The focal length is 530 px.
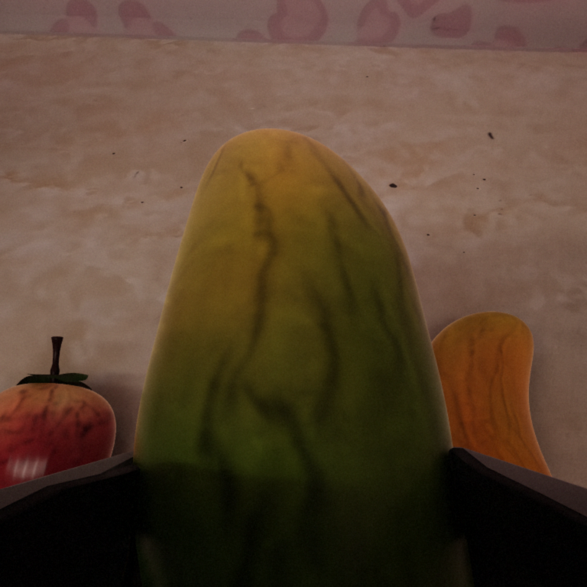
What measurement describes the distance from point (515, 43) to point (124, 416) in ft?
1.617

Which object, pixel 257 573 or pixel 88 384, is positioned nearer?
pixel 257 573

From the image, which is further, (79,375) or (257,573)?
(79,375)

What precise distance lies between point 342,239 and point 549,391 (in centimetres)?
19.4

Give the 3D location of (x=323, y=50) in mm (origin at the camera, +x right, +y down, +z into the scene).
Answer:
(27, -221, 478)

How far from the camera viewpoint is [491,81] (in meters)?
0.435

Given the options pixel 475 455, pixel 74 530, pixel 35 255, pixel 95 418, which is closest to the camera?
pixel 74 530

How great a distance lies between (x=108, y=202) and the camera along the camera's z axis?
0.335 metres

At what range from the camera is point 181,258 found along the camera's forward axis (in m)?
0.095

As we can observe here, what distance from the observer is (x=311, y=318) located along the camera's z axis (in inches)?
2.98

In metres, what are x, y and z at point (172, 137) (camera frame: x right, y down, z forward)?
(-0.089, -0.114, 0.384)

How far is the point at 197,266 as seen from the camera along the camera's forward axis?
8.8cm

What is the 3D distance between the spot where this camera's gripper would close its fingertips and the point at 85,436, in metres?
0.131

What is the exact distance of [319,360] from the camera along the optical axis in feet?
0.233

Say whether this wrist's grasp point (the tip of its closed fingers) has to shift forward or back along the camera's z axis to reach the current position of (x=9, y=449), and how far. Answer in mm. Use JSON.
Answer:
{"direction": "forward", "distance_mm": 96}

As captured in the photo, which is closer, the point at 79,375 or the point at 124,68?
the point at 79,375

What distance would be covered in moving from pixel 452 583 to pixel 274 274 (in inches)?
1.85

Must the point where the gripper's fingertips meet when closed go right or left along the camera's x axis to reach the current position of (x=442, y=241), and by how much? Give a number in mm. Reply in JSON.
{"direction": "right", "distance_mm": 87}

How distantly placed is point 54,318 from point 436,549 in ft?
0.832

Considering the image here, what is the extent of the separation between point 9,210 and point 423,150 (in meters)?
0.278

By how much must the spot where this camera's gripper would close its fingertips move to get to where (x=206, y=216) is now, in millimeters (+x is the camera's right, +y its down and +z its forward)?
(-17, -45, 12)

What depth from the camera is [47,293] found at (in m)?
0.284

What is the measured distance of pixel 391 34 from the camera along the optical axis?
1.675ft

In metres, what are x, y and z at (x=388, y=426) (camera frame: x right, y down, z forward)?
(0.012, 0.017, 0.069)

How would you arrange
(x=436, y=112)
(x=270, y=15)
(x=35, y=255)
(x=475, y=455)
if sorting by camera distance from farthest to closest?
1. (x=270, y=15)
2. (x=436, y=112)
3. (x=35, y=255)
4. (x=475, y=455)

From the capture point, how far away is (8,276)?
0.962ft
